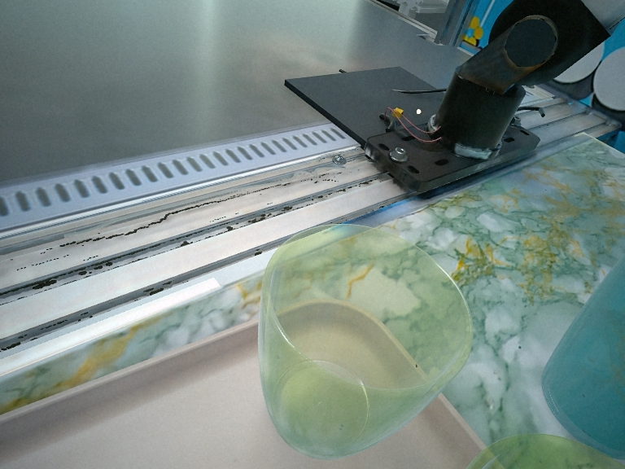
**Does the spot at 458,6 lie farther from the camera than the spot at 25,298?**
Yes.

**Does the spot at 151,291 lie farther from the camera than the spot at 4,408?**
Yes.

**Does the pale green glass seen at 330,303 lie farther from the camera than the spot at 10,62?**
No.

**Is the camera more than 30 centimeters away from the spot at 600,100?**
Yes.

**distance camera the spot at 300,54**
52.9 centimeters.

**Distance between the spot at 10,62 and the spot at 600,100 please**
68.8 centimeters.

